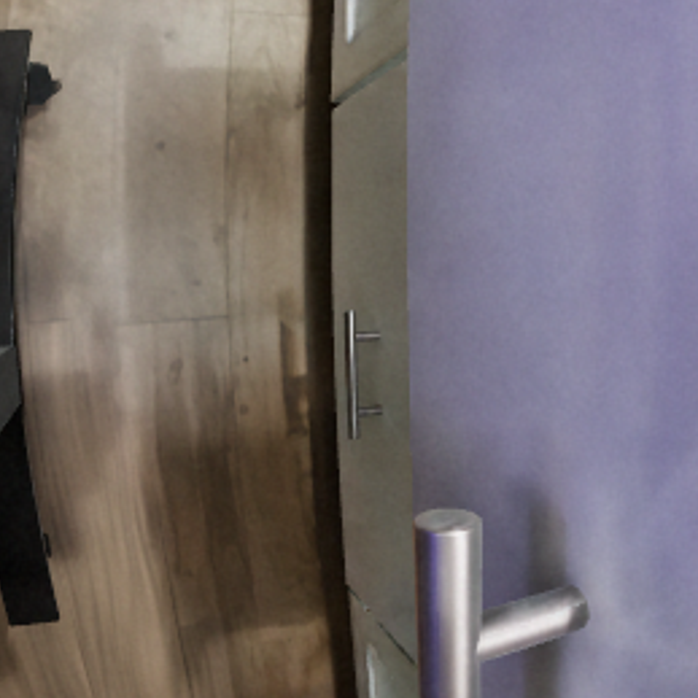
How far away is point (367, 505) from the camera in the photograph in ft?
2.447

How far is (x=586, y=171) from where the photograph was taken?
0.115 m

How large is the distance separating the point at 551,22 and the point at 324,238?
0.824 metres

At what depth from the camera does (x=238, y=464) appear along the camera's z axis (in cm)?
92.7

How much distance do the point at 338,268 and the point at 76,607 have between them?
1.953ft

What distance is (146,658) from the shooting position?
90.2cm

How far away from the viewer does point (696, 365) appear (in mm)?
93

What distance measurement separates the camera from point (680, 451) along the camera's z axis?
0.097 meters

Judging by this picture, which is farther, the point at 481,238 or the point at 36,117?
the point at 36,117

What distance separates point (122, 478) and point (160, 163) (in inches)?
16.43

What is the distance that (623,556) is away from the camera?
11.0 centimetres

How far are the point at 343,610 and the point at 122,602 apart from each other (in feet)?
1.127

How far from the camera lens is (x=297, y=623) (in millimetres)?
979

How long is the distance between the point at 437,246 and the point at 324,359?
78.5 cm

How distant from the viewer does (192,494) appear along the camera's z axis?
2.980 feet

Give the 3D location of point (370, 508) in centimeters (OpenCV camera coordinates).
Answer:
(2.2, 17.7, 73.8)

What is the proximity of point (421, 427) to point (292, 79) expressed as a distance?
81.6 centimetres

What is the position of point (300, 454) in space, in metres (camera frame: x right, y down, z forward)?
(-0.071, 0.149, 0.957)

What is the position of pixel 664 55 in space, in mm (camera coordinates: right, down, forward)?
(49, -49, 94)
